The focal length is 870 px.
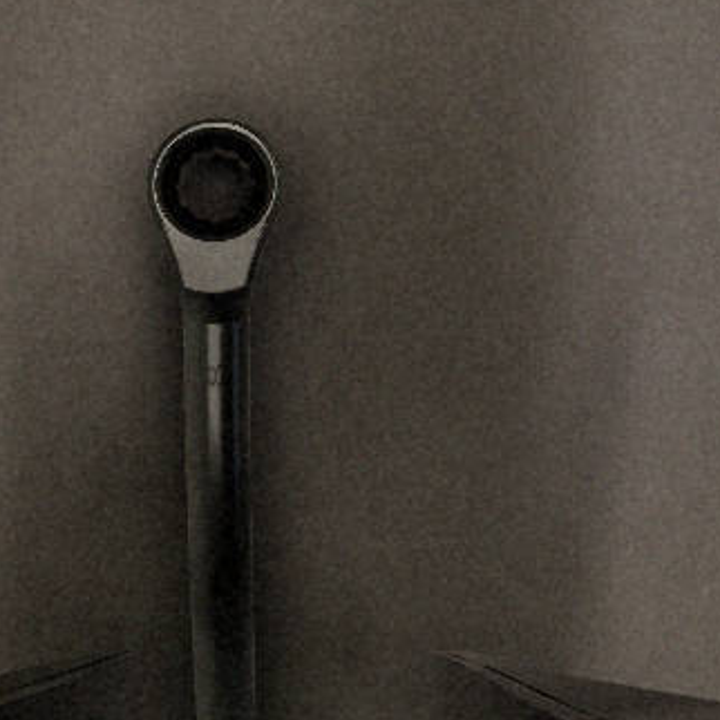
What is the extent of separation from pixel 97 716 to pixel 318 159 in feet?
0.272

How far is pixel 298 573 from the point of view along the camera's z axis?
130 mm

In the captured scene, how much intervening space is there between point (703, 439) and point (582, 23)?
7.0 centimetres

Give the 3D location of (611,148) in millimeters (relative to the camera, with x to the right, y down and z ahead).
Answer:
(39, -34, 131)

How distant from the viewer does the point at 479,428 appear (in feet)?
0.432

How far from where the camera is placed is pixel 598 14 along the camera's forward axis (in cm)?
12.9

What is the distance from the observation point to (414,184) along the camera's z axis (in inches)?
5.04

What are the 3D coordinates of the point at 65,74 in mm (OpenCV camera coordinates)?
(-43, -44, 122)

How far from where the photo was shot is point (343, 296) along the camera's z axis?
5.04 inches

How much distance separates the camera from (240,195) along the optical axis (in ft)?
0.412

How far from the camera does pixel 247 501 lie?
12.3 centimetres

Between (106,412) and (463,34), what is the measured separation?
0.079m

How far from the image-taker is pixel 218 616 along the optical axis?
12.3 centimetres

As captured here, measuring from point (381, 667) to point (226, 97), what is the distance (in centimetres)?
9.2

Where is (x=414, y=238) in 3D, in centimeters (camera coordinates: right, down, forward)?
(0.8, -1.8, 12.9)

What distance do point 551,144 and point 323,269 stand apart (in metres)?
0.040

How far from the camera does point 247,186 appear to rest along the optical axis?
126 mm

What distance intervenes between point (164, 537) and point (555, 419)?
0.063 meters
